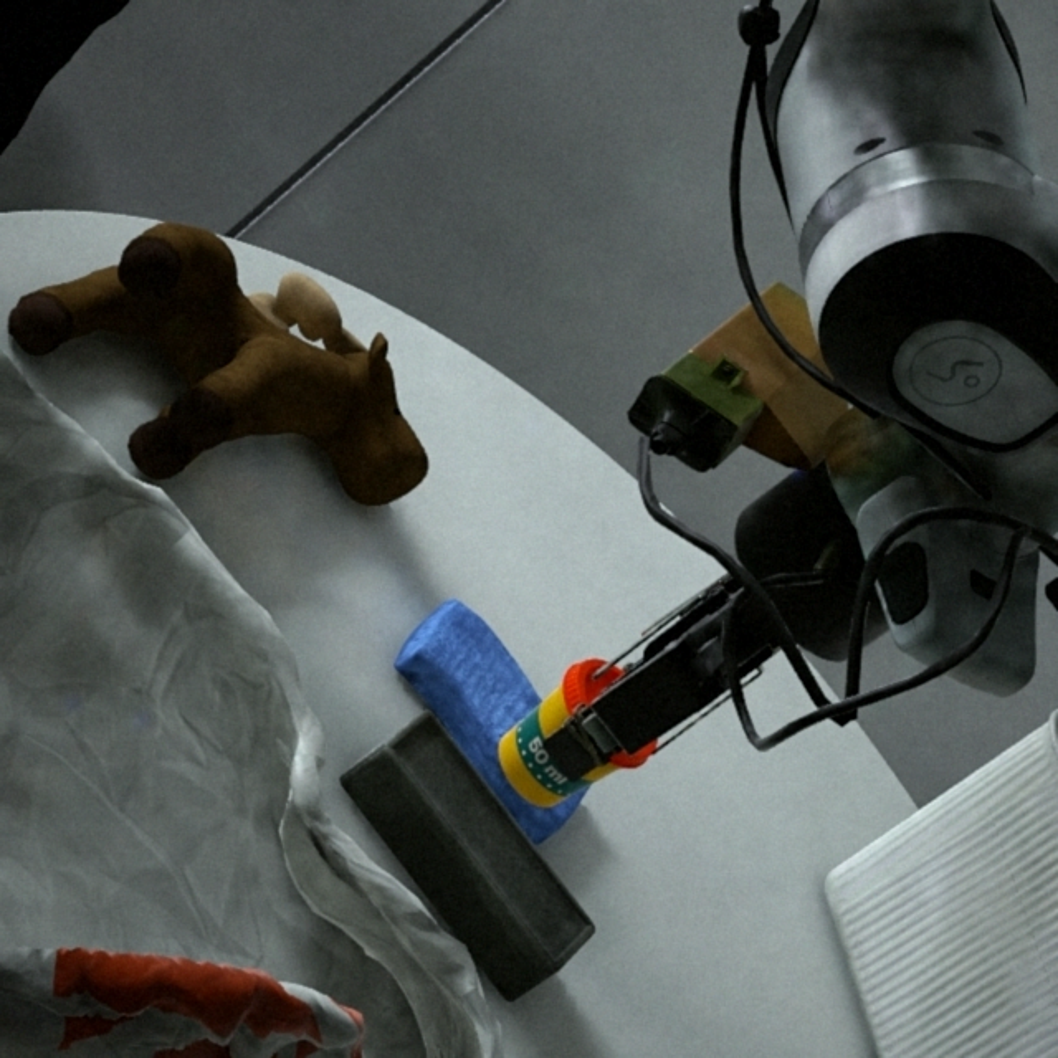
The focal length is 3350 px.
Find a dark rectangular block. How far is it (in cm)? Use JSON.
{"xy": [435, 819], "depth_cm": 145.4}
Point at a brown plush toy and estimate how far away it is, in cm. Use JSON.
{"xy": [260, 366], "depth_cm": 150.5}
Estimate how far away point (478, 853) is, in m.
1.46
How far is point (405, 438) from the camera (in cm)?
158.8
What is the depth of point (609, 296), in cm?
215.1
